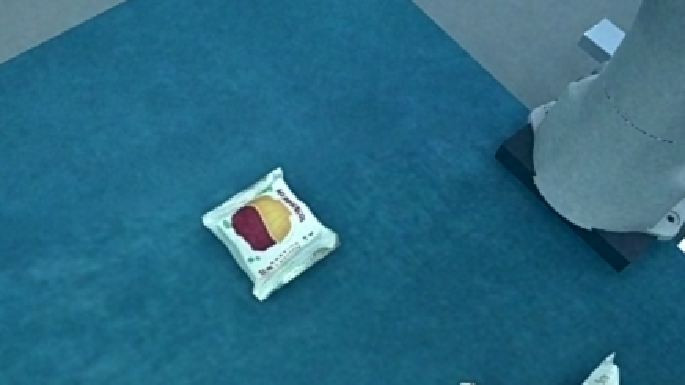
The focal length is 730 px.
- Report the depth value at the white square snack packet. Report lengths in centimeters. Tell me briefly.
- The depth is 70.4 cm.
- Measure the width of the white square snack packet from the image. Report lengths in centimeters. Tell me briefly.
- Best guess: 8.5 cm.
